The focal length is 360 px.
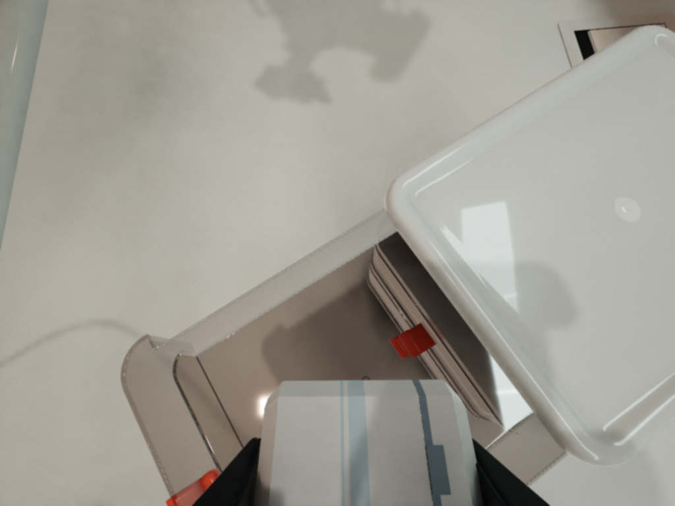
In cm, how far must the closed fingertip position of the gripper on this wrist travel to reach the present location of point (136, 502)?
25.0

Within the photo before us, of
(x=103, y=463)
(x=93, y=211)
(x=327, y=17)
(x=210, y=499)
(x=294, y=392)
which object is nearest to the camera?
(x=210, y=499)

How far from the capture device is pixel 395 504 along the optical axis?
8.1 cm

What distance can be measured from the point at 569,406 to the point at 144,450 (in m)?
0.281

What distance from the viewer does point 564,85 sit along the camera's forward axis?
16.4 cm

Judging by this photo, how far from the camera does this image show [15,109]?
368 mm

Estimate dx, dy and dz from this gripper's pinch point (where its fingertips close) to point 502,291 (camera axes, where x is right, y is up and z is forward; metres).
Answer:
(0.057, 0.042, 0.041)

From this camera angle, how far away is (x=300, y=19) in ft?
1.251

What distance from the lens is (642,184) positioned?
6.00 inches

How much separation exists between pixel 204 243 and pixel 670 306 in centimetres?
30.1

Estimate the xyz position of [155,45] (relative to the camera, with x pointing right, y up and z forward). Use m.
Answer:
(-0.190, 0.217, 0.377)

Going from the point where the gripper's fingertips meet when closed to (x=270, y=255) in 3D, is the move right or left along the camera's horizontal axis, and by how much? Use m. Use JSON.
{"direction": "left", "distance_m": 0.065}

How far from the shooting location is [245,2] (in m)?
0.390

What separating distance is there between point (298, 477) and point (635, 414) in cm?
12.1

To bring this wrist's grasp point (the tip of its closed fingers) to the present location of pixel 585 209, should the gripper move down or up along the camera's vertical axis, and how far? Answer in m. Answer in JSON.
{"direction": "up", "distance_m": 0.076}

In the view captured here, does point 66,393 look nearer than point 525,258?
No

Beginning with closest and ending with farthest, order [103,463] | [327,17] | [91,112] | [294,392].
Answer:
1. [294,392]
2. [103,463]
3. [91,112]
4. [327,17]

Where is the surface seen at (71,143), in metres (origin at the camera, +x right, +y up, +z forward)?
(-0.254, 0.105, 0.346)

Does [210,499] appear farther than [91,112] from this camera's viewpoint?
No

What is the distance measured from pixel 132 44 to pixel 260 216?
244mm

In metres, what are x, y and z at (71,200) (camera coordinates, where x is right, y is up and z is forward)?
(-0.241, 0.048, 0.329)

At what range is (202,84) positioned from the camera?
0.361m

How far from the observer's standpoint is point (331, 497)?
82 millimetres

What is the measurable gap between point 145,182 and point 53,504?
0.842 ft

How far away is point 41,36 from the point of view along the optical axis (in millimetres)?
385

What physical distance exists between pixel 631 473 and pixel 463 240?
9.78 inches

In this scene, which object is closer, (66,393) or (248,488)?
(248,488)
